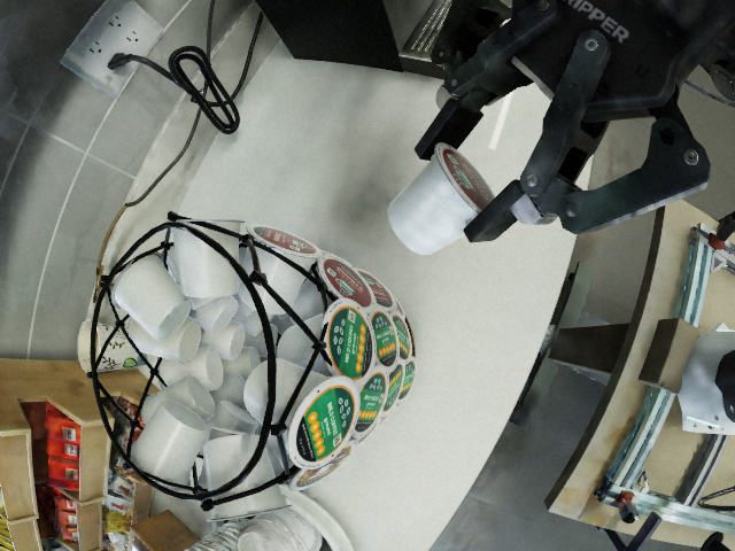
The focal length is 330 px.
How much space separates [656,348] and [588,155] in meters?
0.494

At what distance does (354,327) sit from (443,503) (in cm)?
30.2

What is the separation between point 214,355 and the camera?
258 millimetres

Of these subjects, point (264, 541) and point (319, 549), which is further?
point (319, 549)

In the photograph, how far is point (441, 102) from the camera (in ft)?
0.482

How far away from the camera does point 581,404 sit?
1003 millimetres

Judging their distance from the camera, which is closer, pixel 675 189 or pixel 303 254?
pixel 675 189

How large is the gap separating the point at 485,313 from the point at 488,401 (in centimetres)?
10.0

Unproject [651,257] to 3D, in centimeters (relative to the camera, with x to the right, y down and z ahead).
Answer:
(51.0, -3.2, 44.1)

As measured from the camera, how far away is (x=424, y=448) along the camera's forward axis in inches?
13.71

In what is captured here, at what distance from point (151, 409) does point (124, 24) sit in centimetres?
48.5

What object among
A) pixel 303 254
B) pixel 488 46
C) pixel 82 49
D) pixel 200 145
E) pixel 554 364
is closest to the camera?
pixel 488 46

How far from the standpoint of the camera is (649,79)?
6.4cm

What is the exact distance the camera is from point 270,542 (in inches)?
11.30

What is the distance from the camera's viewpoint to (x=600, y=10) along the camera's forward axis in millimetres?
69

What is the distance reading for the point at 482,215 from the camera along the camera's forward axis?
13.6 cm

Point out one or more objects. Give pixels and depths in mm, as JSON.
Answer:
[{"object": "coffee pod rack", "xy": [258, 280], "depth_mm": 132}]

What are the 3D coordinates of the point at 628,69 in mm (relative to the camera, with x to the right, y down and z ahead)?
(85, -67, 69)
